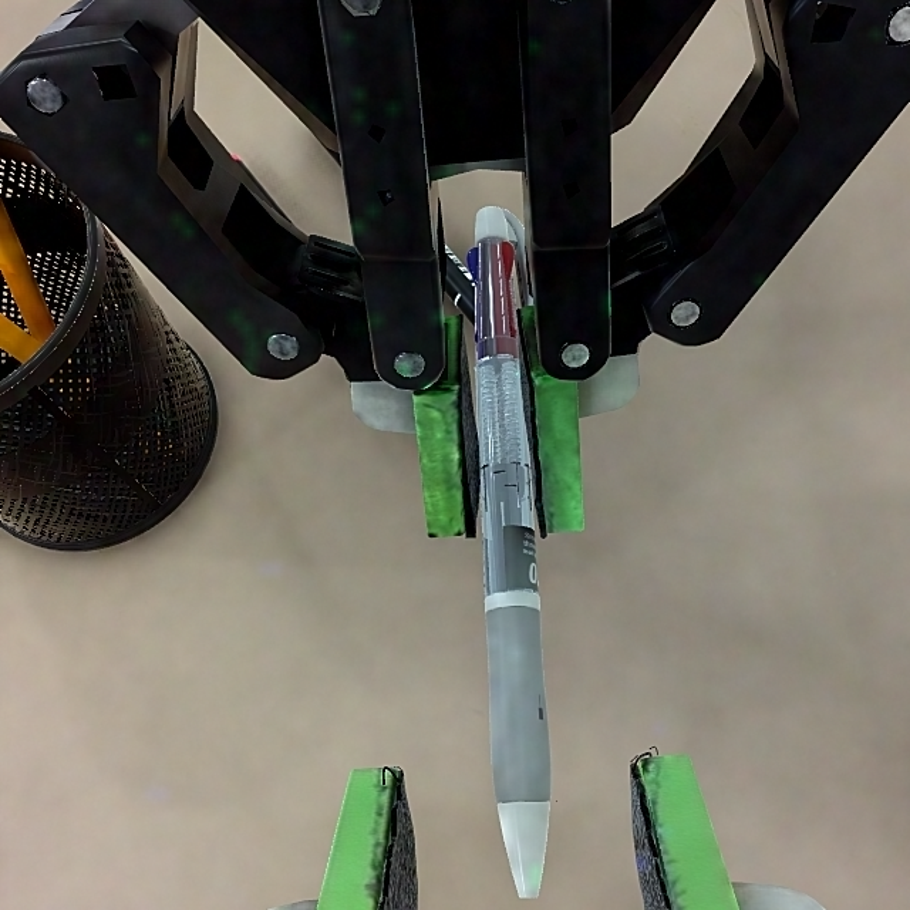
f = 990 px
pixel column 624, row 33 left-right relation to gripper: right
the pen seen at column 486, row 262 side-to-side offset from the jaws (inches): left 0.3
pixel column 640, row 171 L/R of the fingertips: right
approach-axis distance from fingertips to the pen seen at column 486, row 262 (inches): 3.4
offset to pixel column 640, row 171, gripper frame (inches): right 1.8, up 3.9 and forward 9.0
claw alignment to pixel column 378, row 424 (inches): left 1.0 and up 2.1
